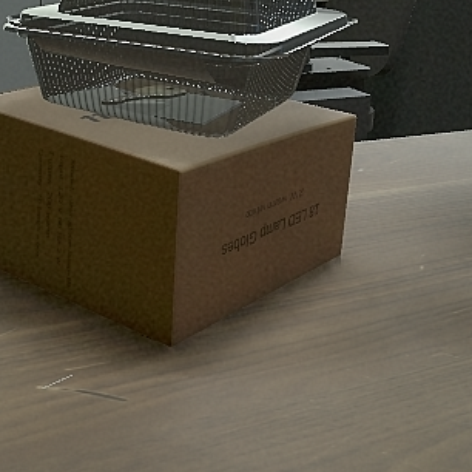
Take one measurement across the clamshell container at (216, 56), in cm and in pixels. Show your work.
True span: about 16.0 cm
Opposite edges: (6, 24), (308, 54)
Span in pixels = sqrt((308 - 6)^2 + (54 - 24)^2) = 303 px
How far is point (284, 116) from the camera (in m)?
0.456
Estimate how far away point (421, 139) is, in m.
0.744
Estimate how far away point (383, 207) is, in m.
0.578
